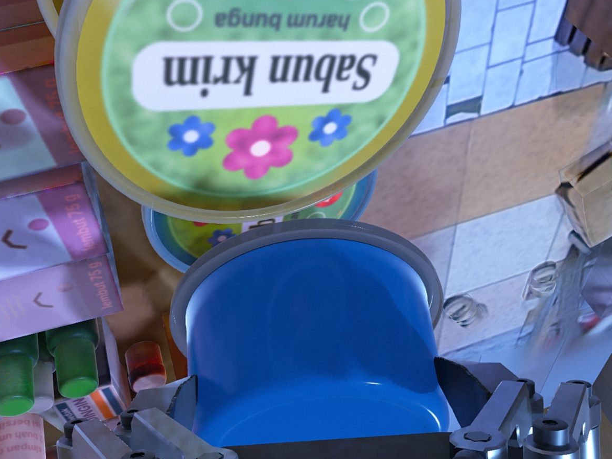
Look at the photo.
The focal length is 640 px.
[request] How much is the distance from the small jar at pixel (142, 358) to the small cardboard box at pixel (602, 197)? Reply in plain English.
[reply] The straight-line distance between the small jar at pixel (142, 358) and the small cardboard box at pixel (602, 197) is 1.753 metres.
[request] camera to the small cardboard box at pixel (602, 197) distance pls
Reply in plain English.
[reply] Seen from the camera, the small cardboard box at pixel (602, 197) lies at a depth of 1.882 metres.
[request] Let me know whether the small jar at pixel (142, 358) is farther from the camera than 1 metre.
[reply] Nope
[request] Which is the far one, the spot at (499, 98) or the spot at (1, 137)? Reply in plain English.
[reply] Ranking the spot at (499, 98) and the spot at (1, 137) by depth, the farther comes out as the spot at (499, 98).
